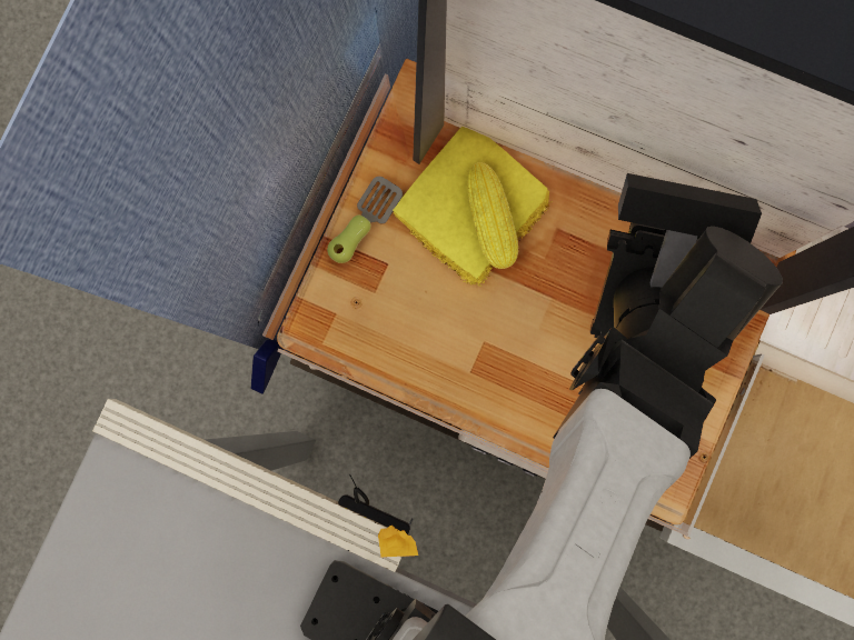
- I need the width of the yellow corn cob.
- Around 3.2 cm
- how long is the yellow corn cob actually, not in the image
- Around 9.9 cm
